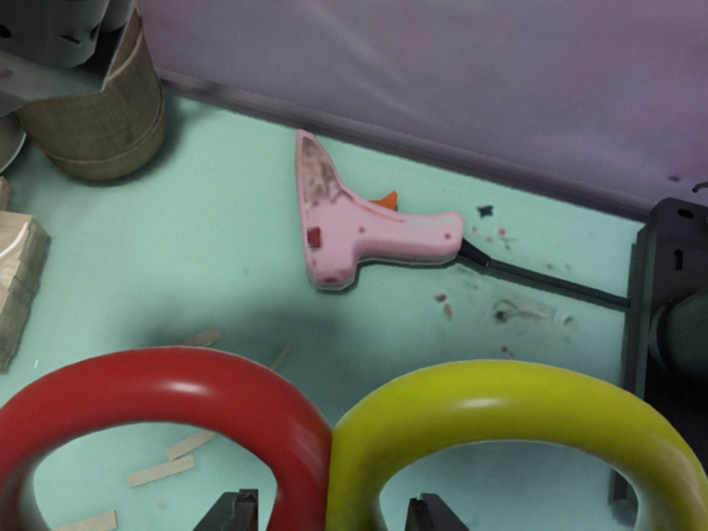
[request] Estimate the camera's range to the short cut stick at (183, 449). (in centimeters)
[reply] 35.8 centimeters.
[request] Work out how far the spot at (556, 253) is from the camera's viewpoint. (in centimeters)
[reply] 43.7 centimeters.
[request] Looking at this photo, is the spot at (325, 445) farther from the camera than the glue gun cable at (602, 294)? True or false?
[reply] False.
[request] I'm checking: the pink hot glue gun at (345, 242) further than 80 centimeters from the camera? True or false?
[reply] False.
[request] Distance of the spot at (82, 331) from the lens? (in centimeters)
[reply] 38.3 centimeters.
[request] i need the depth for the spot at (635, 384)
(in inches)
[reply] 14.6 inches.
